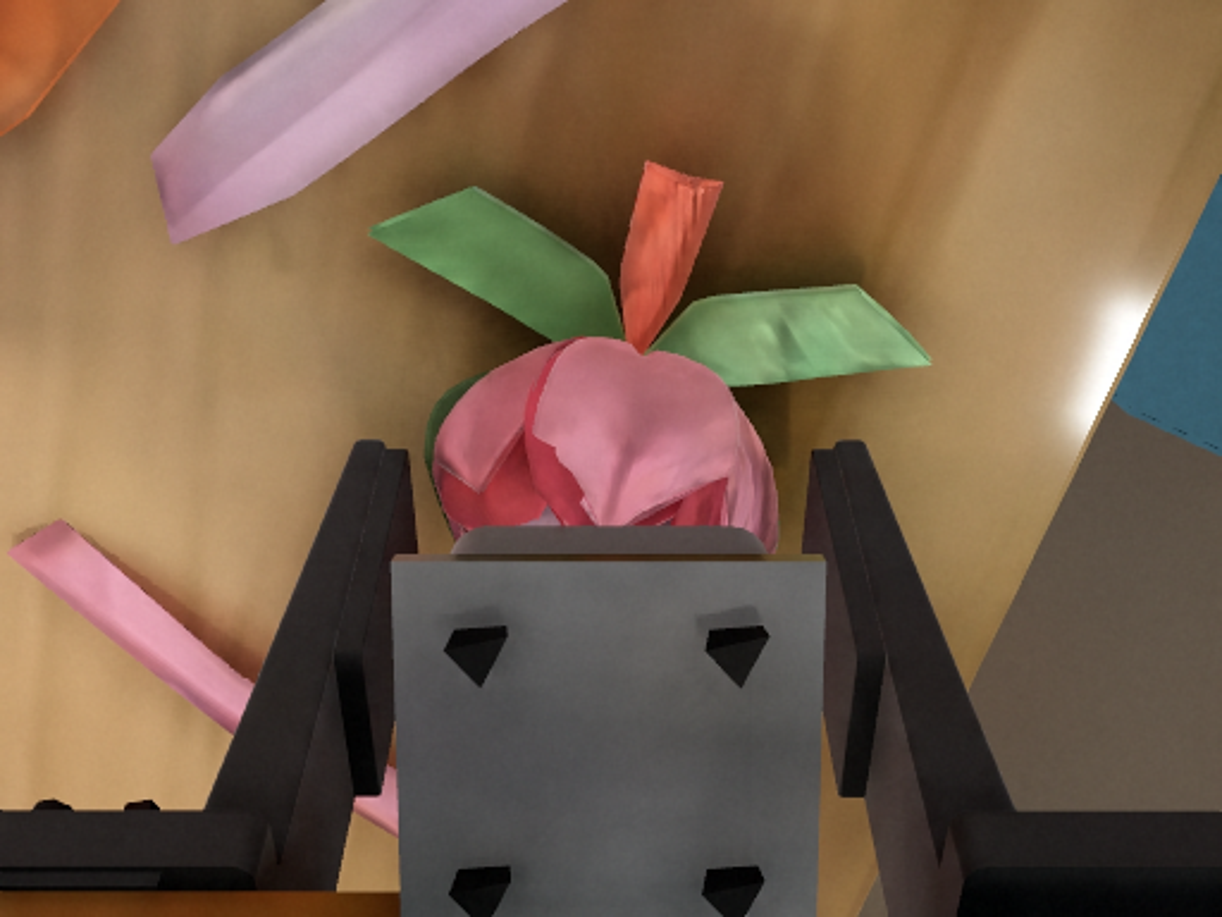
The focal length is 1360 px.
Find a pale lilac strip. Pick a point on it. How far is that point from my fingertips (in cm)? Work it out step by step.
Where the fingertips would meet: at (609, 514), depth: about 18.5 cm
Pale lilac strip: at (337, 91), depth: about 18.1 cm
Ahead = object depth - fingertip depth = 18.1 - 18.5 = -0.4 cm
Right of the fingertips: about -3.6 cm
Down from the fingertips: about -5.6 cm
Distance = sqrt(ahead^2 + right^2 + down^2) = sqrt((-0.4)^2 + (-3.6)^2 + (-5.6)^2) = 6.7 cm
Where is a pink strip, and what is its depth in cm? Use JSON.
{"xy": [87, 586], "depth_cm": 21.7}
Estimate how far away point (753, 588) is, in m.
0.09
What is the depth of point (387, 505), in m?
0.17
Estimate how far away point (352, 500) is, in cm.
16.7
